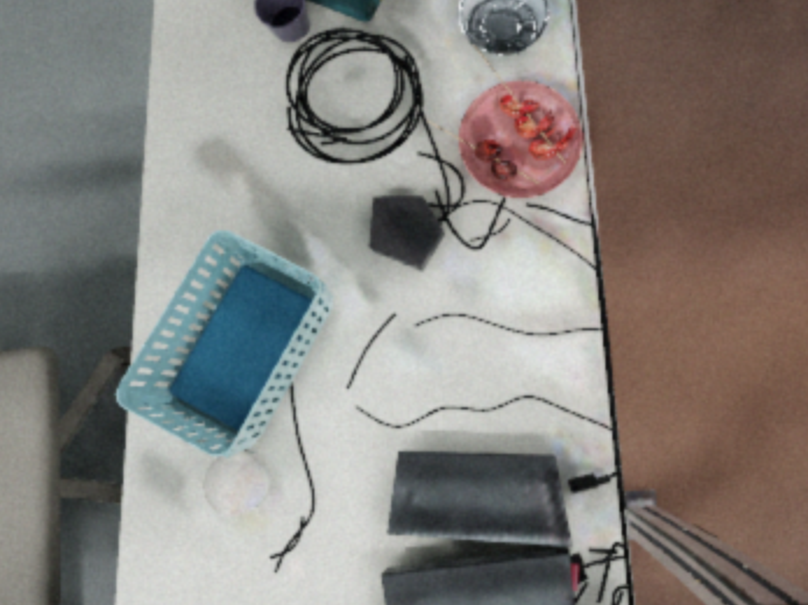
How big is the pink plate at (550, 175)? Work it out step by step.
Real size ~ 19.3 cm
Edge pixels: (458, 139), (582, 139)
Size in the image = 582 - 458 = 124 px
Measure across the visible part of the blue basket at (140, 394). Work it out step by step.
Real size ~ 27.4 cm
Edge pixels: (175, 437), (276, 255)
Size in the image = sqrt((276 - 175)**2 + (437 - 255)**2) = 208 px
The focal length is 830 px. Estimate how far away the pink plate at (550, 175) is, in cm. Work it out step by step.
Depth = focal length * real size / size in the image = 830 * 19.3 / 124 = 129.2 cm
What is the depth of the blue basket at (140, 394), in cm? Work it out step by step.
Depth = focal length * real size / size in the image = 830 * 27.4 / 208 = 109.3 cm
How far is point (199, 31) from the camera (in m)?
1.38
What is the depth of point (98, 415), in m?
1.91
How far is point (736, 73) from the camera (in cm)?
134.3
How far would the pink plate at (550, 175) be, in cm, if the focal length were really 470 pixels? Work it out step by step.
Depth = focal length * real size / size in the image = 470 * 19.3 / 124 = 73.2 cm
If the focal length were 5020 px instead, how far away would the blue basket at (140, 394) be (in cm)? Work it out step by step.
Depth = focal length * real size / size in the image = 5020 * 27.4 / 208 = 661.3 cm
